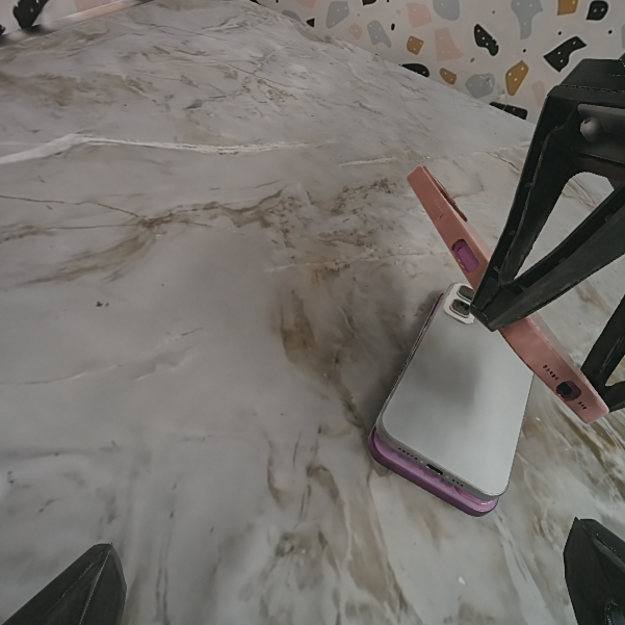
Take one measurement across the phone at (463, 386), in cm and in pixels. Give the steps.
Physical size: about 7.1 cm
Edges: (409, 358), (523, 418)
Size in pixels = sqrt((523 - 409)^2 + (418 - 358)^2) = 129 px
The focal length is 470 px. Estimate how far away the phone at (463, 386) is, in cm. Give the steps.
Distance = focal length * physical size / size in pixels = 470 * 7.1 / 129 = 25.9 cm
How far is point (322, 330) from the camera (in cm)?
28.3
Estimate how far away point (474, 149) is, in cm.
50.7
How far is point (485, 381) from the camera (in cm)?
27.0
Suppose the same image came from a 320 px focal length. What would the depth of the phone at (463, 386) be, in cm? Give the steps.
Distance = focal length * physical size / size in pixels = 320 * 7.1 / 129 = 17.6 cm
